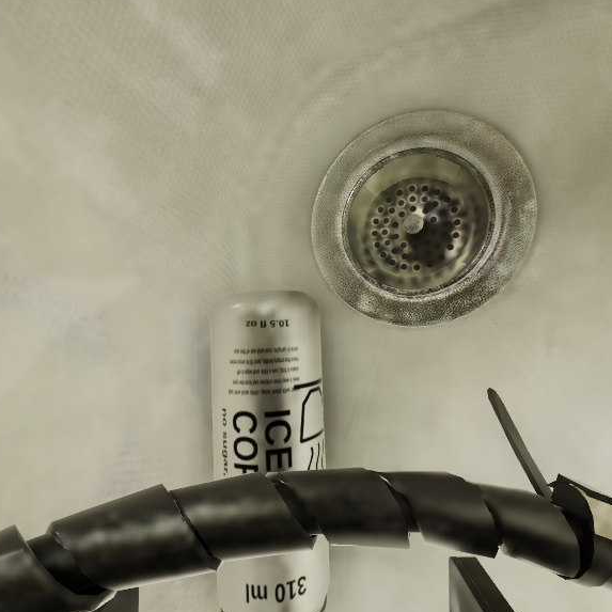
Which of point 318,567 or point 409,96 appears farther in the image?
point 409,96

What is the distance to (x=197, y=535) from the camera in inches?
1.83

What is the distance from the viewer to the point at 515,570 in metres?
0.17

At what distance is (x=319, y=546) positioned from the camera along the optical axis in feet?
0.54

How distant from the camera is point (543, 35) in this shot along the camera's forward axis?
6.63 inches

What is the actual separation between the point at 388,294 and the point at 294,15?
143 mm

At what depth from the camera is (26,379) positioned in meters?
0.11

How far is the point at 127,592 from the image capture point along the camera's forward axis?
9.0 centimetres

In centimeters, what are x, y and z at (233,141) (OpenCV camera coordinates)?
(-4.0, -9.0, 19.4)

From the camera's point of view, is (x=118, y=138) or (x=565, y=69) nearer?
(x=118, y=138)

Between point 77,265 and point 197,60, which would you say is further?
point 197,60

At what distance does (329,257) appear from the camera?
8.12 inches

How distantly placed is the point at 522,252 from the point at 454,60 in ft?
0.35

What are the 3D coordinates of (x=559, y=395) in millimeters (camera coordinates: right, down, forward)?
(120, 43, 164)

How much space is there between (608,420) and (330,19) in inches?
9.06

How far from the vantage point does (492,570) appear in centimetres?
17.0

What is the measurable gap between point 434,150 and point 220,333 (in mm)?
149
